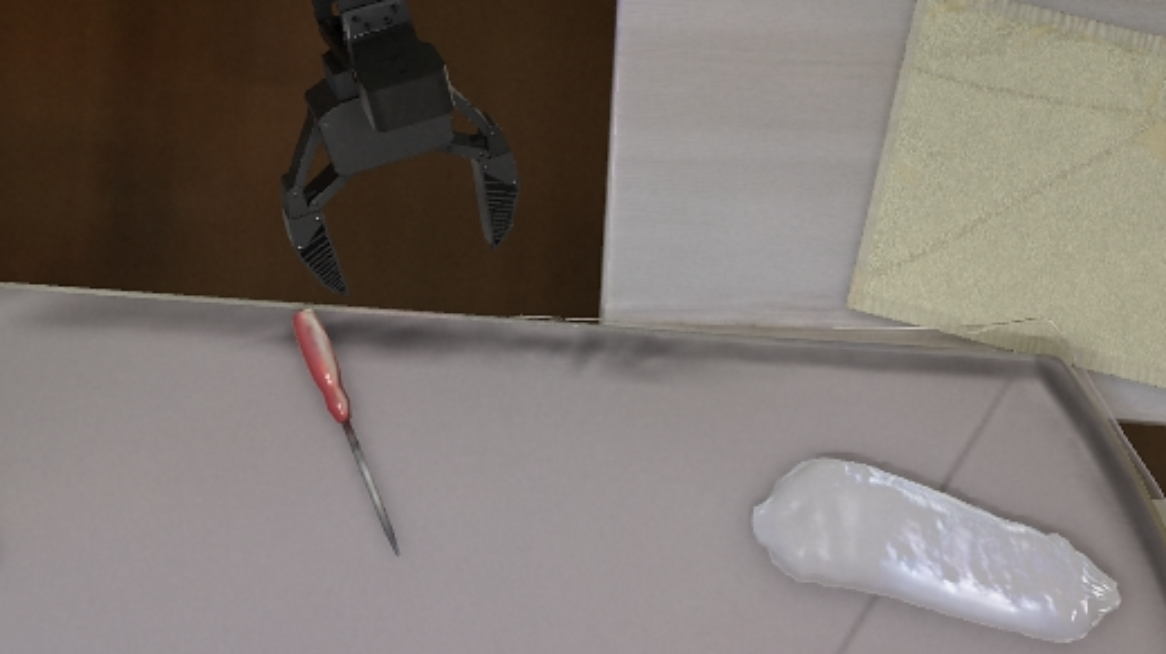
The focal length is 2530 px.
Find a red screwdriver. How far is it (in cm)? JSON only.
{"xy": [317, 366], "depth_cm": 167.8}
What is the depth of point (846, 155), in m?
1.802
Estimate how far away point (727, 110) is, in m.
1.811
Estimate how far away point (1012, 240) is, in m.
1.780
